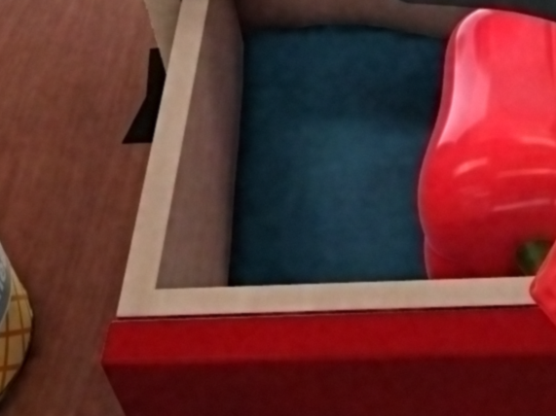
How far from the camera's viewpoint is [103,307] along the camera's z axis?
12.53 inches

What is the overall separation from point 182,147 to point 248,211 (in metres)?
0.04

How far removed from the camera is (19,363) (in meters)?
0.31

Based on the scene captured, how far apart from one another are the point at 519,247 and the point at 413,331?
0.04 m

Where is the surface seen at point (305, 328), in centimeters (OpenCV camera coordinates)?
(0.4, 1.9, 19.3)

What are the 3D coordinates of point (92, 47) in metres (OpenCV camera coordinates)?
(-0.059, -0.051, 0.397)

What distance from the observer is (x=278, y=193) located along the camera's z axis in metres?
0.27

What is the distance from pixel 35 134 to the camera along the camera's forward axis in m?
0.37

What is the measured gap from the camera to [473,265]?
22.2 centimetres

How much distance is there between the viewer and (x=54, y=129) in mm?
372

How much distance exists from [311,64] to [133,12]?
141 mm

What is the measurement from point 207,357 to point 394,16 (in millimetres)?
120

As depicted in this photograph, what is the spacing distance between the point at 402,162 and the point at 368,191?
1.0 cm

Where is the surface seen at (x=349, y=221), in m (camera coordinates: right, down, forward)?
(0.015, 0.003, 0.259)

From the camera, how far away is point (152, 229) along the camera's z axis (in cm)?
21.3

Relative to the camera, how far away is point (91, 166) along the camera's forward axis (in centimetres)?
35.7

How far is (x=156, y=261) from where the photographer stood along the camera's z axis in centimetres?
20.8
